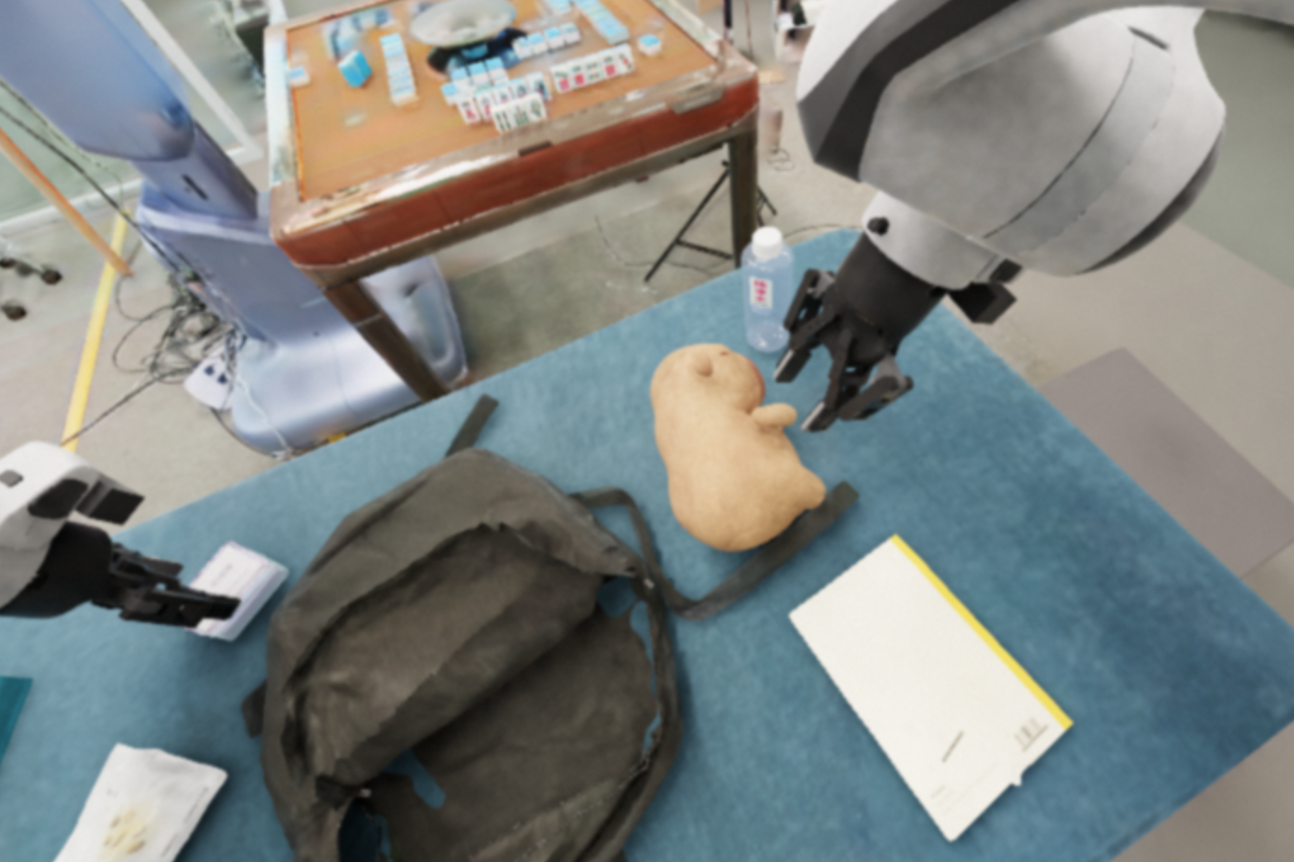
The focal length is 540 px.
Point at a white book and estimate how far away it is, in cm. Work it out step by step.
Position in the image: (953, 744)
Opposite edges: (868, 728), (991, 637)
Span in the image = sqrt((991 - 868)^2 + (728 - 637)^2) = 153 px
Actual span: about 14.4 cm
Depth = focal length * actual span / span in the image = 540 * 14.4 / 153 = 50.8 cm
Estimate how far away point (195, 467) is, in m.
1.651
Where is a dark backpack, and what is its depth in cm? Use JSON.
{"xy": [374, 658], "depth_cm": 43.7}
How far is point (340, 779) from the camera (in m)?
0.425
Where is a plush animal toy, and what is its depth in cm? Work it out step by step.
Position in the image: (739, 482)
Opposite edges: (689, 345), (765, 542)
Span in the image = sqrt((765 - 689)^2 + (542 - 345)^2) = 211 px
Actual span: about 20.2 cm
Depth = focal length * actual span / span in the image = 540 * 20.2 / 211 = 51.7 cm
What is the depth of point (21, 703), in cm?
55.6
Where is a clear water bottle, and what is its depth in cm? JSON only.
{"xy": [758, 290], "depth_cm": 60.3}
